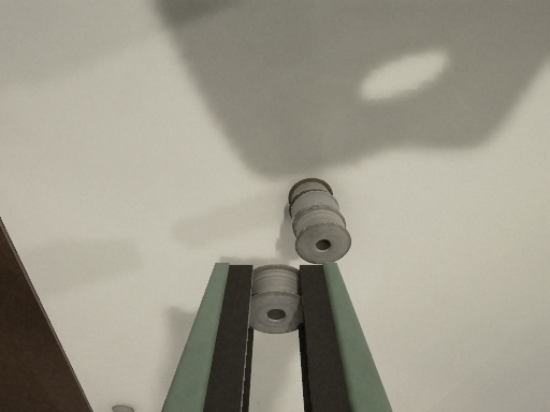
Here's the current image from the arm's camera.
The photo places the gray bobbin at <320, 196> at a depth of 119 millimetres.
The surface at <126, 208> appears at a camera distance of 144 millimetres.
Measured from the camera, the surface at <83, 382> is 253 millimetres away.
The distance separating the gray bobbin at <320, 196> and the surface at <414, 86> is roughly 57 millimetres.
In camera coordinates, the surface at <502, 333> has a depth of 209 millimetres.
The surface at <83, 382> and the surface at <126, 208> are 215 millimetres apart.
